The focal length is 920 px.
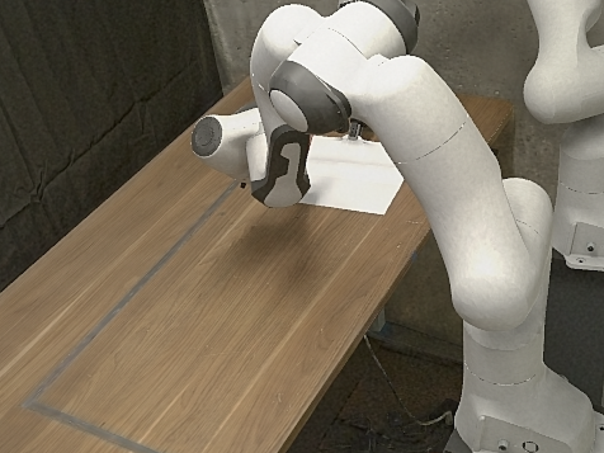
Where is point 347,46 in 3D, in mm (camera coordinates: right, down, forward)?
(56, -223, 1141)

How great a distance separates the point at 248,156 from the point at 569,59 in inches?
21.57

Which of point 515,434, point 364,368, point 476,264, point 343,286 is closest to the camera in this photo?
point 476,264

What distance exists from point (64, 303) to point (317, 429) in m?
1.053

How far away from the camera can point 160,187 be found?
2.122 meters

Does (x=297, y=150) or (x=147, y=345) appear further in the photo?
(x=147, y=345)

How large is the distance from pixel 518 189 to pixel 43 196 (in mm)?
1200

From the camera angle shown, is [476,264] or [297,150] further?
[297,150]

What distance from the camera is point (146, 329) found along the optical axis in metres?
1.719

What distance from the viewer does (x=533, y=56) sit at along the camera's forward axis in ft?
7.088

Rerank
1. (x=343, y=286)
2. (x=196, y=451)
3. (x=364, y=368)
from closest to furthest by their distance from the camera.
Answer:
(x=196, y=451) < (x=343, y=286) < (x=364, y=368)

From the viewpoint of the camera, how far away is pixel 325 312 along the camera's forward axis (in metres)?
1.701

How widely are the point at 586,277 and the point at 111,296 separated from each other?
91.2cm

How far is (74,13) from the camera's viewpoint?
2118 mm

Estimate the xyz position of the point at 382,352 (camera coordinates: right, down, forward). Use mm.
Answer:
(248, 388, 2847)

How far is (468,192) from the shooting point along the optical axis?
1.132 metres

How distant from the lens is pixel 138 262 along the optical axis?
189.5 centimetres

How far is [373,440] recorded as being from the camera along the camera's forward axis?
2.554 metres

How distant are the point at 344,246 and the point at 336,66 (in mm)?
764

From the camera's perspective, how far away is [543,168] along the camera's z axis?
2315mm

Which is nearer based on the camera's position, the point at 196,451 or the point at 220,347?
the point at 196,451

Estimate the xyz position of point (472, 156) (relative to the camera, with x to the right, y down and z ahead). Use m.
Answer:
(0.207, -0.085, 1.127)

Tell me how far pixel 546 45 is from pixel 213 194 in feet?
2.717
